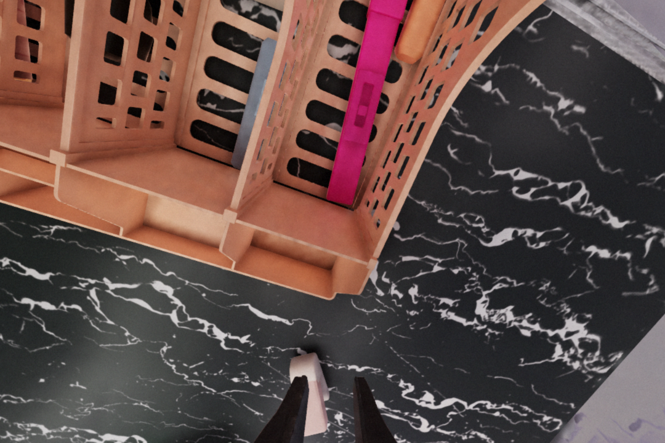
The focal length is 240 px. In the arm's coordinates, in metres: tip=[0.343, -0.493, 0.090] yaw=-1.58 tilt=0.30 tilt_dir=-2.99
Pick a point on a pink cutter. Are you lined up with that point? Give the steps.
Pink cutter: at (372, 51)
Going straight down, the gripper lands at: (330, 280)
Gap right in the image ≈ 0.031 m
Gap up in the image ≈ 0.196 m
Image right, in the arm's axes = (cos(yaw), sin(yaw)) = (cos(-1.58), sin(-1.58)) = (-0.009, -1.000)
Image up, in the arm's axes = (-sin(yaw), cos(yaw)) = (1.000, -0.009)
Move = gap right × image right + gap up × image up = 0.031 × (-0.009, -1.000) + 0.196 × (1.000, -0.009) = (0.196, -0.033) m
Target = tip + move = (0.343, -0.493) + (0.196, -0.033) = (0.539, -0.526) m
Length of the move = √(0.196² + (-0.033)²) = 0.199 m
Lined up (within 0.02 m)? 0.199 ≥ 0.02, so no
